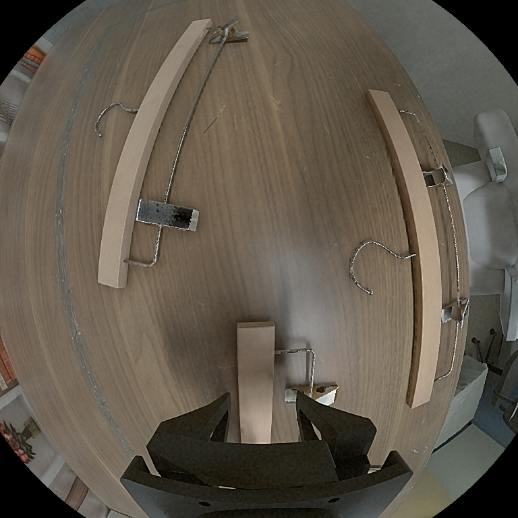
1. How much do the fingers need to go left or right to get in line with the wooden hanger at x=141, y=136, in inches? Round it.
Left by 4 in.
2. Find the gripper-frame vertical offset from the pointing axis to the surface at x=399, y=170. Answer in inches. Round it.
Up by 7 in.
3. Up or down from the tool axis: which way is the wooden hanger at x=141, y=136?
Up.
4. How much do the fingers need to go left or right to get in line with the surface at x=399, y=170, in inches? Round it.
Right by 5 in.
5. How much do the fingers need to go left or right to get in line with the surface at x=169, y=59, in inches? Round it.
Left by 4 in.
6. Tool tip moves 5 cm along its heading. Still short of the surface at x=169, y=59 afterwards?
No.
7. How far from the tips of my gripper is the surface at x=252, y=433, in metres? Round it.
About 0.05 m.
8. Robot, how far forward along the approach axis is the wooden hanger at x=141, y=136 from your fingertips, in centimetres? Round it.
About 2 cm.
